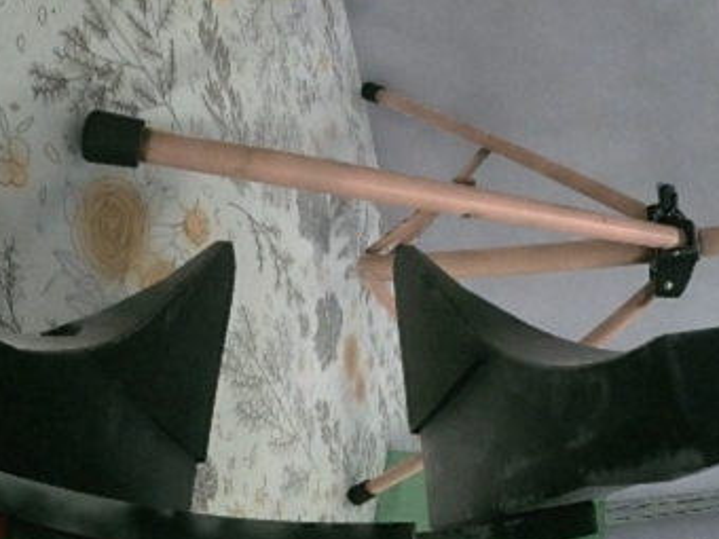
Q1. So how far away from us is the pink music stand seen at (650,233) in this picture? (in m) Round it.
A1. Around 0.25 meters.

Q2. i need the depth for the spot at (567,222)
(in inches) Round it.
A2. 9 inches.

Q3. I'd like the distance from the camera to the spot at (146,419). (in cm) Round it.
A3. Somewhere near 9 centimeters.

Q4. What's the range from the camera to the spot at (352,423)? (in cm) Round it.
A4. Its depth is about 44 centimeters.

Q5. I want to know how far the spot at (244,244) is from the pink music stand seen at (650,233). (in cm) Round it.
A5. Looks like 22 centimeters.

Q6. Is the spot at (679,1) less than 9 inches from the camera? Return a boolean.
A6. false

